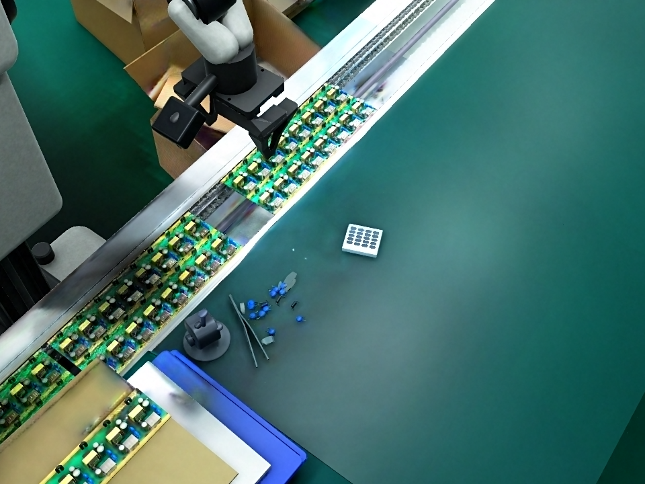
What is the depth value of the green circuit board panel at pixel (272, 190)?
101.8 centimeters
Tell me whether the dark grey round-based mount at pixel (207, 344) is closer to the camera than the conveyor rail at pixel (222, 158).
Yes
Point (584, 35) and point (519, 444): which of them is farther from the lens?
Point (584, 35)
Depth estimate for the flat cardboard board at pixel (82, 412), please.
78.4 centimeters
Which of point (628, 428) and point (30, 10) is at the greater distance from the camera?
Point (30, 10)
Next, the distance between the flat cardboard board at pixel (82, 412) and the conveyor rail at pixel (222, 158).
42.0 centimeters
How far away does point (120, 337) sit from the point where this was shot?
88.9 centimeters
